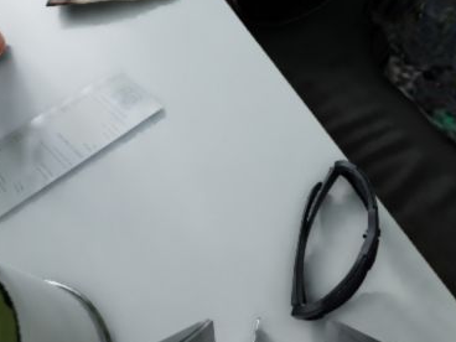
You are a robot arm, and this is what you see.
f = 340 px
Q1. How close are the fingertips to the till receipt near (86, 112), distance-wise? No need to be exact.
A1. Around 33 cm.

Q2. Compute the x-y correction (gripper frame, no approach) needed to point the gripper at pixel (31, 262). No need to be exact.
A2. Left by 19 cm; down by 9 cm.

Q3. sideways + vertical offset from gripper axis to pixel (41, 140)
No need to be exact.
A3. Left by 23 cm; down by 3 cm.

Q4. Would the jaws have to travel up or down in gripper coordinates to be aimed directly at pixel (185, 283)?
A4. Down.

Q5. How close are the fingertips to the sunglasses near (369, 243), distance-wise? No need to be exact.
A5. Around 15 cm.

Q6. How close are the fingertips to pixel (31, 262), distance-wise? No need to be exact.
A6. Around 25 cm.

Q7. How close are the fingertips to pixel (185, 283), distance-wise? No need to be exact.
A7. Around 17 cm.

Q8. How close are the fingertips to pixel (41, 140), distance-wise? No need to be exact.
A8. Around 33 cm.

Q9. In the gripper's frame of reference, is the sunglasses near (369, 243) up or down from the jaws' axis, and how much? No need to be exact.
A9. Down by 6 cm.

